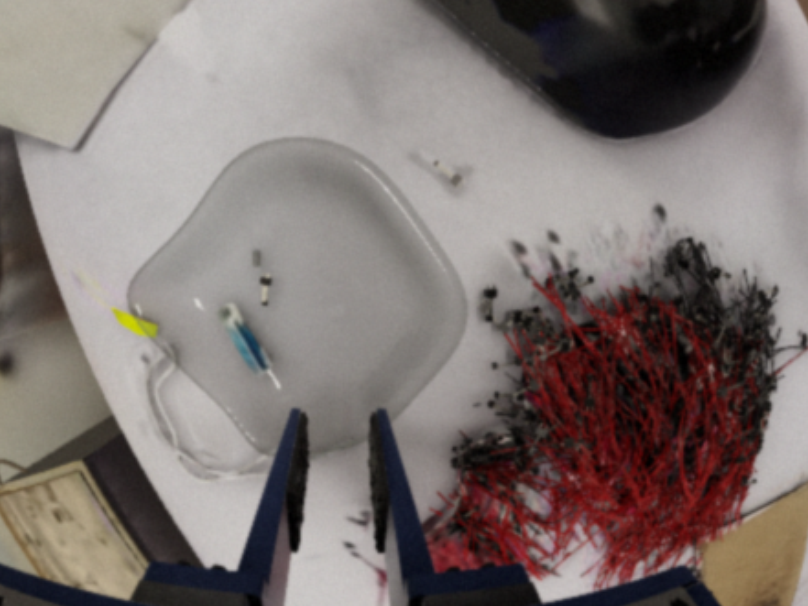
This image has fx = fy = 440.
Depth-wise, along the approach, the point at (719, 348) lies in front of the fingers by 13mm.
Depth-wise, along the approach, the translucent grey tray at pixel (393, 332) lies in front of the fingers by 76mm.
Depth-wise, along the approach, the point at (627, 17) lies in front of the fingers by 6mm.
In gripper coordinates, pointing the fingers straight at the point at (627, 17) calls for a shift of 121mm right and 179mm up.
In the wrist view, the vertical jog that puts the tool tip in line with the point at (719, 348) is 29mm up.
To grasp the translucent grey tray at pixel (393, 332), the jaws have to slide right.
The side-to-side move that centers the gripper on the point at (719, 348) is 203mm right.
